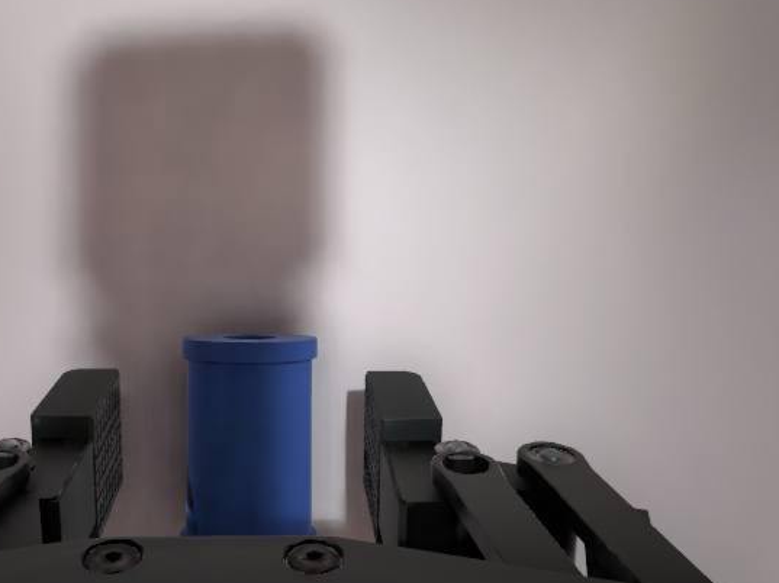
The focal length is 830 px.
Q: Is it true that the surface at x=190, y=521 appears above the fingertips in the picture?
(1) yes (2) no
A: 2
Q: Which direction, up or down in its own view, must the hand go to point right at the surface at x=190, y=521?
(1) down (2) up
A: 1
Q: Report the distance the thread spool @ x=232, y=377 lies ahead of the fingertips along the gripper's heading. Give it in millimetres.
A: 7 millimeters.
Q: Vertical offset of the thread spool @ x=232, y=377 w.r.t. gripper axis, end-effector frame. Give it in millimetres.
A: 6 millimeters up.
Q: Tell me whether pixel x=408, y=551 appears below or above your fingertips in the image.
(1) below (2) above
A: 1
